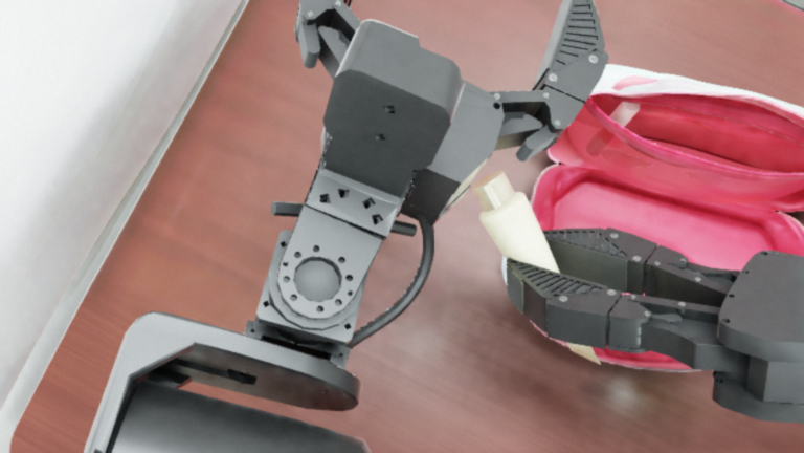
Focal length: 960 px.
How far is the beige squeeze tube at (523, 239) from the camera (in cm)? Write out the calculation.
Physical size ≈ 2.8 cm
Opposite edges: (501, 252), (542, 229)
Size in pixels = √((542 − 501)² + (252 − 229)²) = 47 px
Depth = focal length × physical size / size in pixels = 960 × 2.8 / 47 = 57.2 cm
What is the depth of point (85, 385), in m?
0.758
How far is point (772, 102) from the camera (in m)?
0.616
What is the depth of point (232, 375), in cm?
44.6
